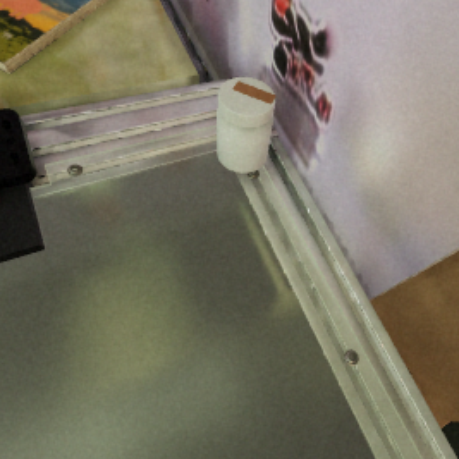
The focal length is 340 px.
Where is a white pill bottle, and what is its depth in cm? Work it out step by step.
Location: (246, 146)
Endpoints: (216, 138), (268, 146)
Size in pixels = sqrt((268 - 216)^2 + (146 - 138)^2) = 53 px
Real size: about 4.5 cm
Depth = focal length * real size / size in pixels = 340 * 4.5 / 53 = 28.9 cm
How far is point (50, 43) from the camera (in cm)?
34.9
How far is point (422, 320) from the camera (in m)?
0.53
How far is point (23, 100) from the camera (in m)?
0.32
